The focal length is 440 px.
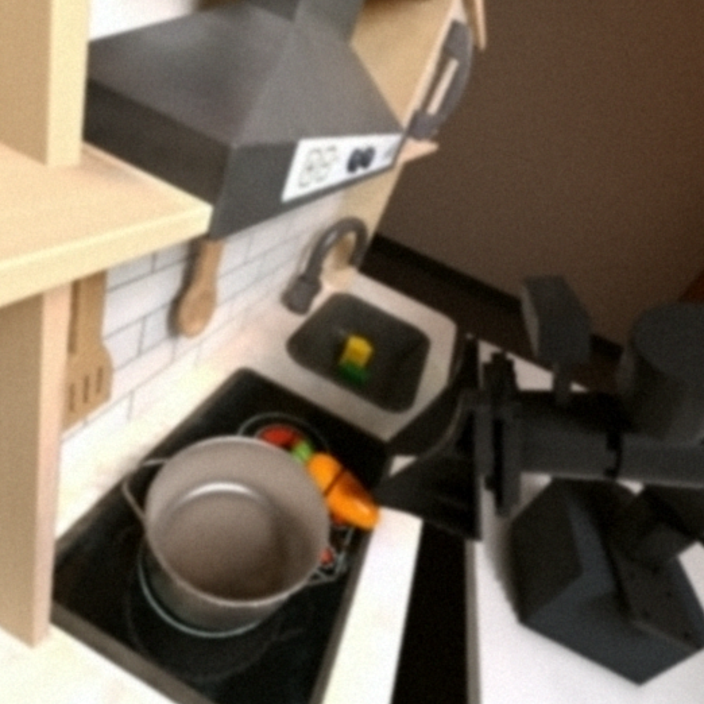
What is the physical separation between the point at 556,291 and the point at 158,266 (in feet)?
0.871

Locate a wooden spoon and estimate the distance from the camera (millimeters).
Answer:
(196, 308), 343 millimeters

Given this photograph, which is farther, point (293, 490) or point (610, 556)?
point (610, 556)

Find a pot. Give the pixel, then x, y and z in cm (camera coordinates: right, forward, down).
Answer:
[229,559], at (-8.7, 31.6, 14.6)

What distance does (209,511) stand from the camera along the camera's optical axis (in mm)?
337

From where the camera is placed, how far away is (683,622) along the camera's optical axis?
44.0cm

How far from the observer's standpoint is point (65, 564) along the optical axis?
273mm

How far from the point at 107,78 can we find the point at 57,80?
2.8 cm

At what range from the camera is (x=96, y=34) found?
0.572ft

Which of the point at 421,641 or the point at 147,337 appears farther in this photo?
the point at 421,641

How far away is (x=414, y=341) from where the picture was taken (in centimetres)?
72.7

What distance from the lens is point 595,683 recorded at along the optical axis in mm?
491

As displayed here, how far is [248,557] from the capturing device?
1.055 ft

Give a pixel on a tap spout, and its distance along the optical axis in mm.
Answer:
(355,259), 682 mm

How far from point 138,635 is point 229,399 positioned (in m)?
0.213

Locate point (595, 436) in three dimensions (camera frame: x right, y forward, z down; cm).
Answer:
(14.7, 27.3, 5.0)

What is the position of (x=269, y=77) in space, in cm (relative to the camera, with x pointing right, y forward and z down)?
(-2.8, 14.3, -9.3)

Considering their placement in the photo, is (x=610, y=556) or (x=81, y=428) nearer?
(x=81, y=428)

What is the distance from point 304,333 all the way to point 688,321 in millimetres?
430

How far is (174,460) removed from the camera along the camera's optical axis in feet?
0.984
